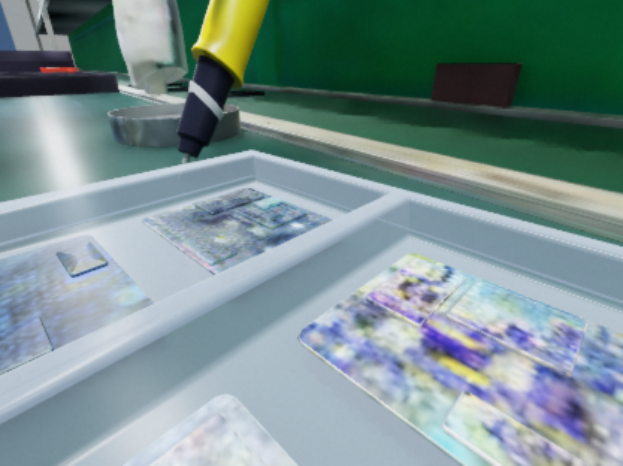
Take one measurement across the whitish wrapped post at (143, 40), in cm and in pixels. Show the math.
Real span: about 13.4 cm
Opposite edges: (119, 45), (183, 34)
Span in the image = sqrt((183 - 119)^2 + (45 - 34)^2) = 65 px
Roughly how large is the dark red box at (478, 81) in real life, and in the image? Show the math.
Real span: about 13.3 cm
Opposite edges: (435, 78), (516, 85)
Span in the image = sqrt((516 - 435)^2 + (85 - 78)^2) = 81 px
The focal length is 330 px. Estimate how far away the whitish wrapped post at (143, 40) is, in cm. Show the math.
Depth = focal length * real span / span in the image = 330 * 13.4 / 65 = 68.0 cm
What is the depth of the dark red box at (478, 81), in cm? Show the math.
Depth = focal length * real span / span in the image = 330 * 13.3 / 81 = 54.2 cm
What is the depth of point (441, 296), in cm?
9.2
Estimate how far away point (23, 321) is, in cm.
8.6
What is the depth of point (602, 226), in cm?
14.8
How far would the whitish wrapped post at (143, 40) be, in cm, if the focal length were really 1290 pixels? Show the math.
Depth = focal length * real span / span in the image = 1290 * 13.4 / 65 = 265.9 cm
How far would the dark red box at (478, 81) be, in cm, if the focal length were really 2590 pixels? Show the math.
Depth = focal length * real span / span in the image = 2590 * 13.3 / 81 = 425.3 cm
